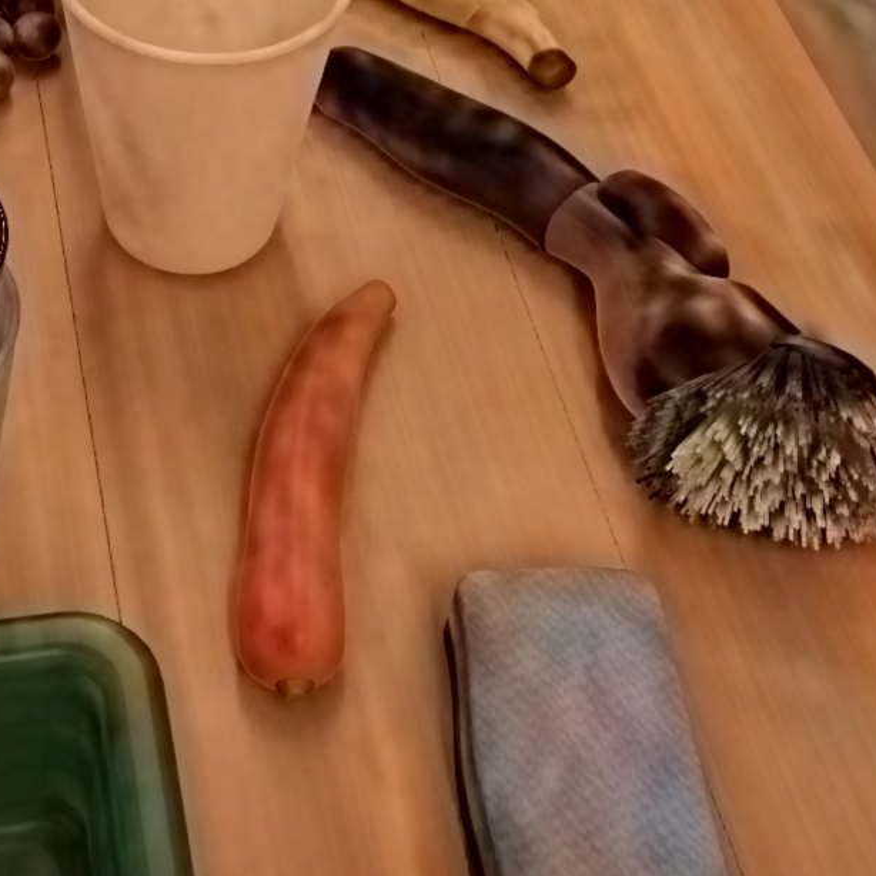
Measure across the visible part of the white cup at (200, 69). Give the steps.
True span ≈ 8.0 cm
Opposite edges: (81, 96), (333, 39)
Span in the image = sqrt((333 - 81)^2 + (96 - 39)^2) = 258 px
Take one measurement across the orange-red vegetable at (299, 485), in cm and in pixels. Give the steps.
True span ≈ 2.7 cm
Opposite edges: (251, 478), (343, 492)
Span in the image = sqrt((343 - 251)^2 + (492 - 478)^2) = 93 px
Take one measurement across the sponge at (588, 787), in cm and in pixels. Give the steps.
True span ≈ 6.2 cm
Opposite edges: (461, 812), (701, 765)
Span in the image = sqrt((701 - 461)^2 + (812 - 765)^2) = 245 px
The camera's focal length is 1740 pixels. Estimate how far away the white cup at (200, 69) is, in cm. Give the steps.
Distance from the camera = focal length * true span / span in the image = 1740 * 8.0 / 258 = 54.0 cm
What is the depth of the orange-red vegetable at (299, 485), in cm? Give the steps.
Distance from the camera = focal length * true span / span in the image = 1740 * 2.7 / 93 = 50.5 cm
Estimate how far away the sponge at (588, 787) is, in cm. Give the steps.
Distance from the camera = focal length * true span / span in the image = 1740 * 6.2 / 245 = 44.0 cm
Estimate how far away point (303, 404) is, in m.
0.514
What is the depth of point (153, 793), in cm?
38.0
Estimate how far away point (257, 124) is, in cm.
52.1
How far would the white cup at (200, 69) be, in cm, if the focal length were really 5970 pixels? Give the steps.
Distance from the camera = focal length * true span / span in the image = 5970 * 8.0 / 258 = 185.1 cm
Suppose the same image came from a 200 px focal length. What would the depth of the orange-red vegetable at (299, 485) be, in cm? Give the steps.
Distance from the camera = focal length * true span / span in the image = 200 * 2.7 / 93 = 5.8 cm
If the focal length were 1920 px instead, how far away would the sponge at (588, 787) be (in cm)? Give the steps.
Distance from the camera = focal length * true span / span in the image = 1920 * 6.2 / 245 = 48.6 cm
